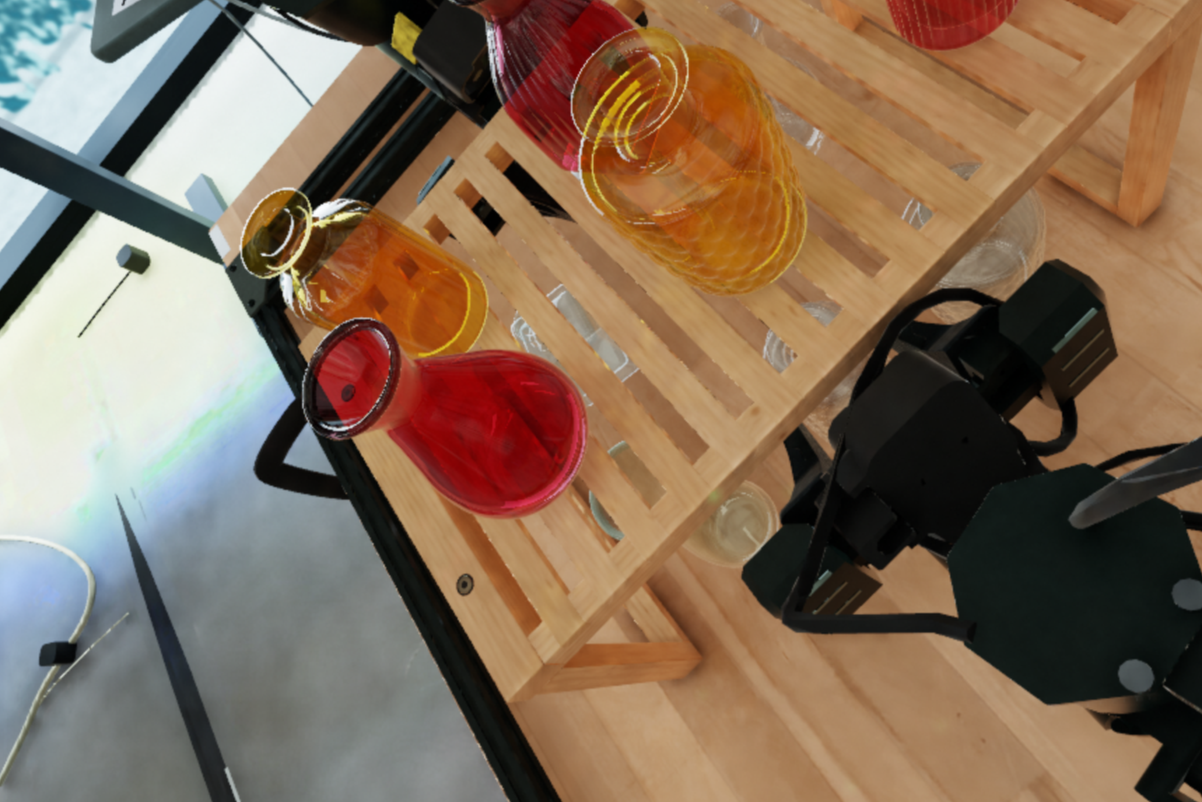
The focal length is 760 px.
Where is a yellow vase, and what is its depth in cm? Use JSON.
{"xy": [658, 174], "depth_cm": 25.4}
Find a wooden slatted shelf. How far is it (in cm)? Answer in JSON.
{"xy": [1153, 27], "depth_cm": 27.9}
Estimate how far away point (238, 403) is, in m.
1.92
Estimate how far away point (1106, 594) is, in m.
0.18
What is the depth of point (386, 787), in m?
1.45
